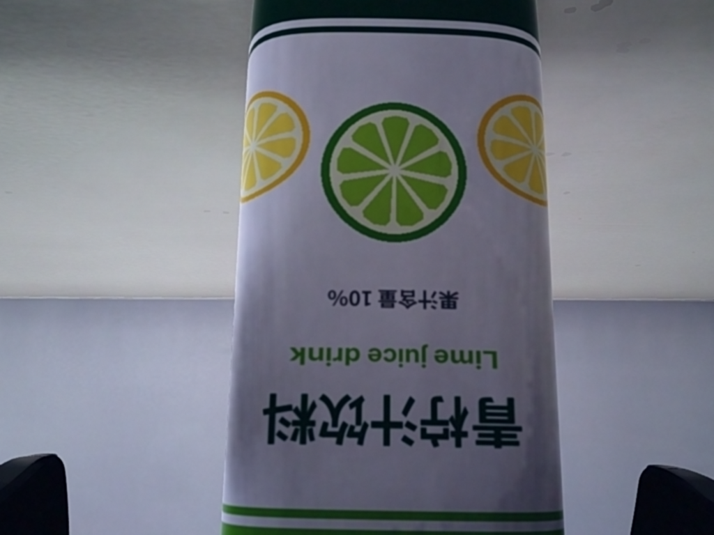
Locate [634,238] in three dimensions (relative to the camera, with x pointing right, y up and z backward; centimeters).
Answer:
(14.2, 1.5, -35.7)

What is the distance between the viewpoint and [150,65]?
198mm

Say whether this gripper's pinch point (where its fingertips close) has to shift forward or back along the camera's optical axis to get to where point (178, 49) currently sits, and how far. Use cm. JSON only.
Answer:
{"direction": "forward", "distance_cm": 7.5}

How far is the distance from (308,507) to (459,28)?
85mm

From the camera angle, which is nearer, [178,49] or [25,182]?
[178,49]

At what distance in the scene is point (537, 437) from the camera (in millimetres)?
109

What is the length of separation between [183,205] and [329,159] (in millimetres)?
210

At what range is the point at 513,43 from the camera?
4.94 inches

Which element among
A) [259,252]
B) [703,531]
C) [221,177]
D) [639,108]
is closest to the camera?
[703,531]

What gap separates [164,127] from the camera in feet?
0.776

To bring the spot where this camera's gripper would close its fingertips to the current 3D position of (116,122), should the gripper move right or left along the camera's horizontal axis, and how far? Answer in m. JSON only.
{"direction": "left", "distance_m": 0.080}

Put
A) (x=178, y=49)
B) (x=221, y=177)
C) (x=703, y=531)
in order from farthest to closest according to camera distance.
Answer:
(x=221, y=177), (x=178, y=49), (x=703, y=531)

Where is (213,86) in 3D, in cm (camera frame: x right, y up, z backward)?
(-4.3, 5.4, -21.0)

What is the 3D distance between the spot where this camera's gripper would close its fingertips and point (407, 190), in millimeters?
53

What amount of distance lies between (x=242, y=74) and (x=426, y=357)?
4.90 inches

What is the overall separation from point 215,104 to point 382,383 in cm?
14.1

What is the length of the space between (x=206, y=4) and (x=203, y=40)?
0.63 inches

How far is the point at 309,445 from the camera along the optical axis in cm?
10.6

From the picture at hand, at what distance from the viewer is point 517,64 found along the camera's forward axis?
0.125m

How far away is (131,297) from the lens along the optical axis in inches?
19.97

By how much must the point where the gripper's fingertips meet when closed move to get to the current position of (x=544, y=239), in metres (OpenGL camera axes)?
(0.032, 0.044, -0.004)

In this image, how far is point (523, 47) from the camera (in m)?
0.126

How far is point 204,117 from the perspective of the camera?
0.229m

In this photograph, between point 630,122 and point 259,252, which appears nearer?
point 259,252

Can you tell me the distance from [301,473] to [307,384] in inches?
0.52

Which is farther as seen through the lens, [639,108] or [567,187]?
[567,187]

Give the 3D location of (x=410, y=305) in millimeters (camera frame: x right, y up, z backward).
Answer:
(9, -6, -111)
